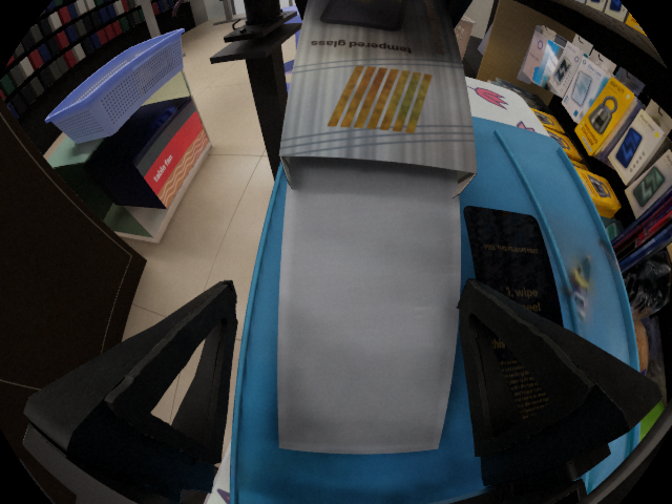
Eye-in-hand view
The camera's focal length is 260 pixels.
proximity winner the blue plastic basket at pixel 96,111 vs point 236,500 ... Point 236,500
proximity winner point 441,134 vs the white patterned table at pixel 503,99 ... Point 441,134
proximity winner point 361,226 vs point 463,49 ... Point 361,226
proximity winner point 105,69 vs point 522,108 ... Point 522,108
true distance the white patterned table at pixel 503,99 to point 105,69 ... 98 cm
